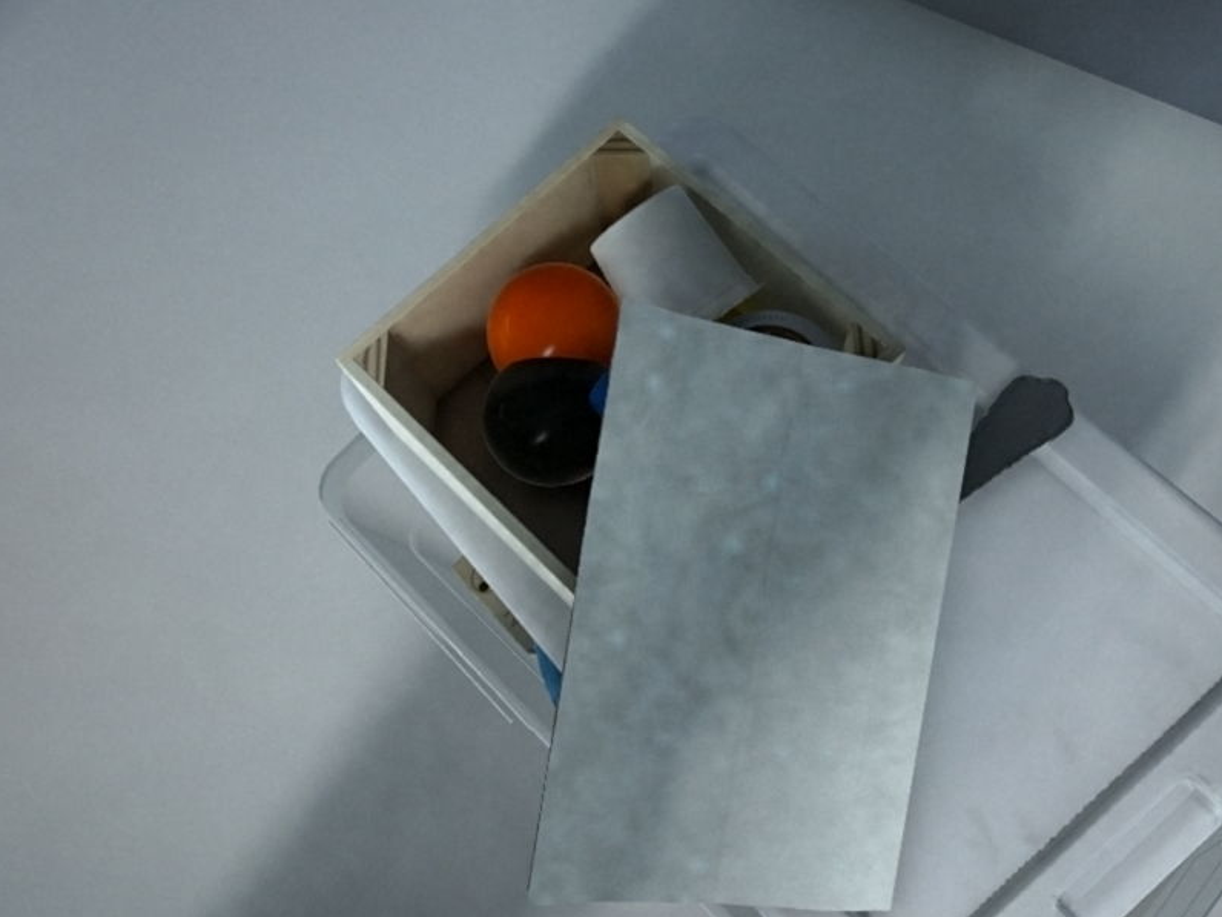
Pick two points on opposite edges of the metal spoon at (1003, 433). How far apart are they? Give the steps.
Actual size ≈ 2.2 cm
Edge pixels: (988, 410), (1021, 459)
Apparent size = √((1021 - 988)² + (459 - 410)²) = 59 px
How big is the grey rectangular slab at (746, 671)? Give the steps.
Actual size ≈ 16.8 cm
Edge pixels: (709, 902), (799, 342)
Apparent size = √((799 - 709)² + (902 - 342)²) = 567 px
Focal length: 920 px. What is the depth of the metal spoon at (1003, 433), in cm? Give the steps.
Depth = focal length × actual size / apparent size = 920 × 2.2 / 59 = 34.3 cm
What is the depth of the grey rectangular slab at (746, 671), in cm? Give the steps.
Depth = focal length × actual size / apparent size = 920 × 16.8 / 567 = 27.3 cm
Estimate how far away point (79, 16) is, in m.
0.639
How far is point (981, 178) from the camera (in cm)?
51.8
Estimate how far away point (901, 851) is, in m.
0.304
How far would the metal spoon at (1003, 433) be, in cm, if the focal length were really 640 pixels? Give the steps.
Depth = focal length × actual size / apparent size = 640 × 2.2 / 59 = 23.9 cm
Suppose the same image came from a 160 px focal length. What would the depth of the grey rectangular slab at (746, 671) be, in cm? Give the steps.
Depth = focal length × actual size / apparent size = 160 × 16.8 / 567 = 4.7 cm
